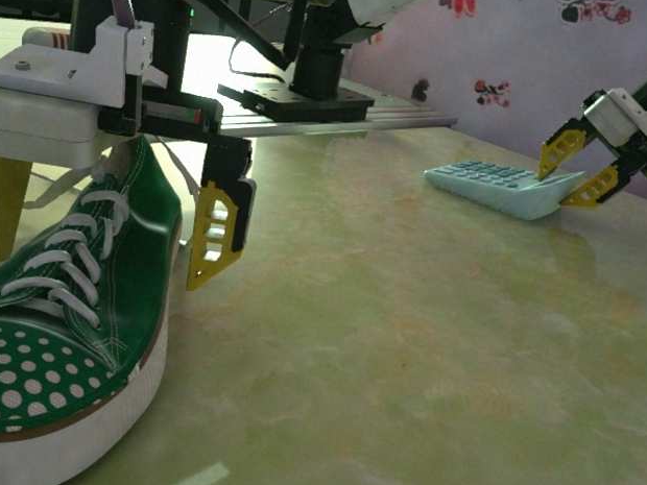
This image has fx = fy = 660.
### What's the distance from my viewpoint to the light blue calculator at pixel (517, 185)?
Looks like 656 millimeters.

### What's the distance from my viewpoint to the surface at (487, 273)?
Looks like 502 millimeters.

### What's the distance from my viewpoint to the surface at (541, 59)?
Looks like 1003 millimeters.

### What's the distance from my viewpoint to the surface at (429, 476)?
Looks like 281 millimeters.

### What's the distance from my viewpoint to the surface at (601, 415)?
Looks like 351 millimeters.

